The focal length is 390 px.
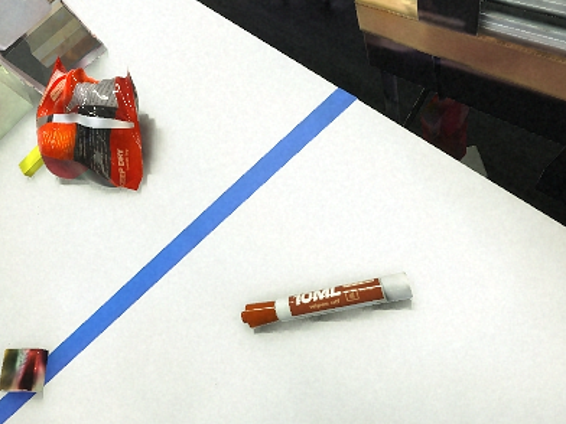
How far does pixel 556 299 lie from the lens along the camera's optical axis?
0.272 m

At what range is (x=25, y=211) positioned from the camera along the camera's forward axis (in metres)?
0.442

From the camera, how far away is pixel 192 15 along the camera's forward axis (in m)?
0.490

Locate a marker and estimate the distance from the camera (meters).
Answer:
(371, 289), 0.283 meters

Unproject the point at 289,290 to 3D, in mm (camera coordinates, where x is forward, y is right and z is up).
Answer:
(316, 2, -62)

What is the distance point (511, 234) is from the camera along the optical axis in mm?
293

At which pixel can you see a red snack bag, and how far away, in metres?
[87, 114], 0.371 metres

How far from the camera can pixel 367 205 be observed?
0.327 meters

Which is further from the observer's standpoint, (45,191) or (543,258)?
(45,191)

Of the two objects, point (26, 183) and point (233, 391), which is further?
point (26, 183)

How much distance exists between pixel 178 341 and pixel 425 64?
11.80 inches

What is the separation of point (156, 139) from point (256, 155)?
5.00 inches

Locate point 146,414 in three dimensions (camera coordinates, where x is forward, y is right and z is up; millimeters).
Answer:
(304, -113, -166)

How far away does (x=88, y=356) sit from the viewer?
33.9 centimetres

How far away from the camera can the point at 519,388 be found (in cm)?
25.8

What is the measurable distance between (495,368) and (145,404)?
0.251 metres

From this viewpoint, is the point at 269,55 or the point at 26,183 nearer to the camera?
the point at 269,55

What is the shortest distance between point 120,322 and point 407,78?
33.9 cm

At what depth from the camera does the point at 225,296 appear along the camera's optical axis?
1.075 ft
